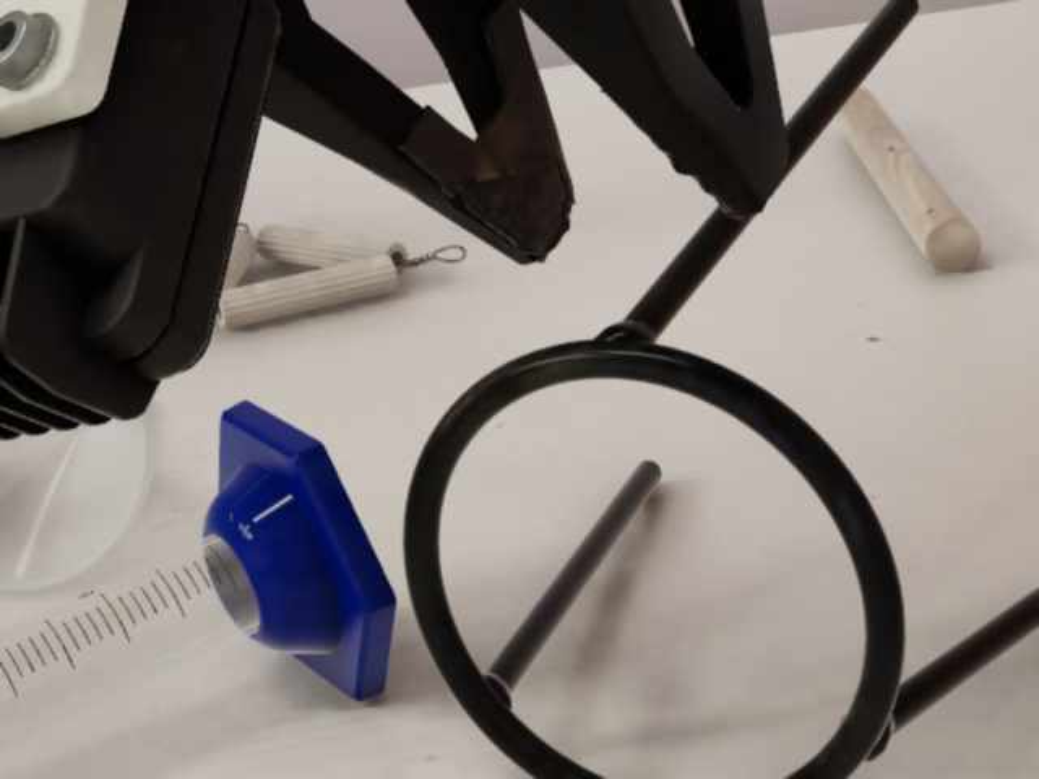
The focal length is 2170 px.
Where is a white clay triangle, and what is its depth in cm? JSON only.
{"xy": [346, 279], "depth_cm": 60.1}
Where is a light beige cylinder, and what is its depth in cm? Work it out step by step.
Position in the image: (908, 192)
Edge pixels: (886, 197), (928, 166)
Span in the image = sqrt((928 - 886)^2 + (197 - 166)^2) = 52 px
True span: about 1.5 cm
Depth = focal length * true span / span in the image = 2170 * 1.5 / 52 = 62.6 cm
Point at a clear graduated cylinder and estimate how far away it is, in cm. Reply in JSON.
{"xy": [267, 512], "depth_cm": 38.0}
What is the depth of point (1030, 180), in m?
0.652
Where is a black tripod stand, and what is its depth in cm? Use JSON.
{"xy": [880, 594], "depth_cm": 31.0}
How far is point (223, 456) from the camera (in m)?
0.402
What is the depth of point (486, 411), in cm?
33.0
